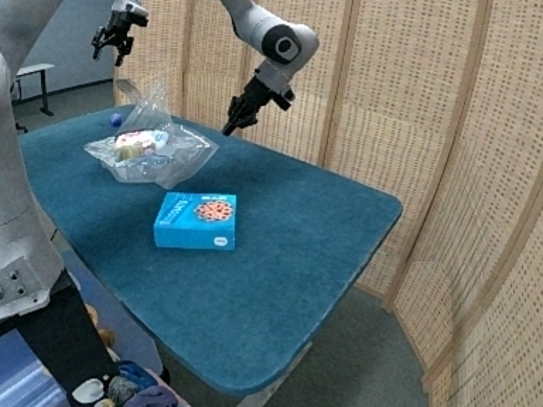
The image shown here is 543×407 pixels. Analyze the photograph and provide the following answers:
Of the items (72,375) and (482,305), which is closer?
(72,375)

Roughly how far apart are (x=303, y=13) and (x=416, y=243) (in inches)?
42.03

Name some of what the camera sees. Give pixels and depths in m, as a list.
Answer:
- blue carton (178, 222): 0.579 m
- clear plastic bag (150, 112): 0.987 m

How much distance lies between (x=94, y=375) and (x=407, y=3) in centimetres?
143.0

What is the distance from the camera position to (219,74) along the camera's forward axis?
151.5 cm

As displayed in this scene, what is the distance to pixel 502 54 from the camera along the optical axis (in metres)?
0.709

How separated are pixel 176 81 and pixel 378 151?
121.8 cm

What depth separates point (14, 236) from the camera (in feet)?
1.181

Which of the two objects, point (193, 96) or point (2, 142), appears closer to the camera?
point (2, 142)

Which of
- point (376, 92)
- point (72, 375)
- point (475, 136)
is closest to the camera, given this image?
point (72, 375)

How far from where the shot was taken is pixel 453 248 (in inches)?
39.07

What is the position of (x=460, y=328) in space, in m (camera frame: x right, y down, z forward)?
(0.657, 0.442, 0.906)

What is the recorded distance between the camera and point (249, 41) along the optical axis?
670mm

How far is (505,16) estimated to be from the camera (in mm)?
661

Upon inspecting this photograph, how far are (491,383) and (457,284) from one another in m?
0.401

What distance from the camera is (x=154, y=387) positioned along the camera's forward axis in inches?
23.42

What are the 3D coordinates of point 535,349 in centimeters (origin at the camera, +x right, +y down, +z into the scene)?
(61.0, 34.5, 49.5)

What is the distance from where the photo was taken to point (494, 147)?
79.8cm
